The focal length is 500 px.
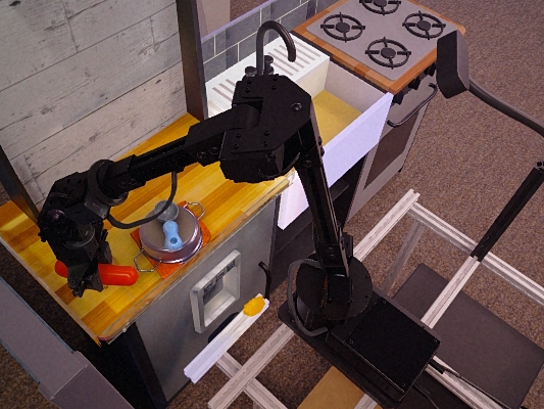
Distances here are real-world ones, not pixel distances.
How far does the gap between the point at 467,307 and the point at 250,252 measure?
403 millimetres

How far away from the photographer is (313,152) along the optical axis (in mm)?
439

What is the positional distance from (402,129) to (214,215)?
0.703 metres

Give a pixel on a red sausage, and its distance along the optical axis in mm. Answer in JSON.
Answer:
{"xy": [114, 271], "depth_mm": 683}

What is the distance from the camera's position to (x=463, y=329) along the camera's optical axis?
2.690 feet

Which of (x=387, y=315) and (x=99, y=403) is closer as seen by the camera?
(x=99, y=403)

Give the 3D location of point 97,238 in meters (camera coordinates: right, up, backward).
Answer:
(-0.227, -0.045, -0.665)

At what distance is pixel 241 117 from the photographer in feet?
1.407

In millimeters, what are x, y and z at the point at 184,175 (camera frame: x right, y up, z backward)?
(-149, 50, -865)

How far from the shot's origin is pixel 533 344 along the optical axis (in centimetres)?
81.2

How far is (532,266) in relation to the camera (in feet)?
4.665

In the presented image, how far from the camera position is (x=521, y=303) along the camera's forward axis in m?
1.350

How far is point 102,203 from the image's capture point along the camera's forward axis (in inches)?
20.28

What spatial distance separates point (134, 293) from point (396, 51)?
757mm

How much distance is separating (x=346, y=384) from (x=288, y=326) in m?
0.391

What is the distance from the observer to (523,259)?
1.435 metres

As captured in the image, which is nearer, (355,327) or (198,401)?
(355,327)

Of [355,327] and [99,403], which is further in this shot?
[355,327]
